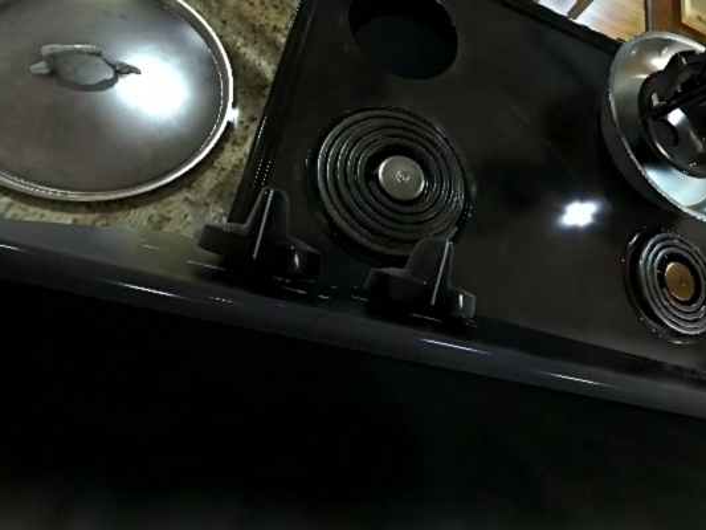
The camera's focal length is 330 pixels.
- For this image, determine the depth of the burner at pixel column 405, row 182.
[A] 38.6 centimeters [B] 80.8 centimeters
- A
- Distance of the spot at column 700, row 497 from the lens?
[A] 8.9 centimeters [B] 12.8 centimeters
- A
- So how far away from us is the stove knob at pixel column 427, row 266 in this picture?
[A] 13.4 centimeters [B] 140.4 centimeters [C] 64.2 centimeters [D] 29.3 centimeters
- A
- depth from camera for the spot at column 225, row 11
[A] 48.1 centimeters [B] 27.1 centimeters [C] 8.6 centimeters [D] 15.2 centimeters
- A
- I'm wondering how far the burner at pixel column 405, row 182 is from the stove knob at pixel column 427, row 266.
[A] 14.3 centimeters [B] 51.9 centimeters [C] 27.2 centimeters [D] 7.5 centimeters
- C
- Please compute the straight-line distance between the spot at column 335, row 391 and the spot at column 245, row 150.
[A] 20.6 centimeters [B] 43.3 centimeters
- B
- Does the spot at column 451, row 512 lie farther from the camera than the spot at column 458, row 31?
[A] Yes [B] No
- B
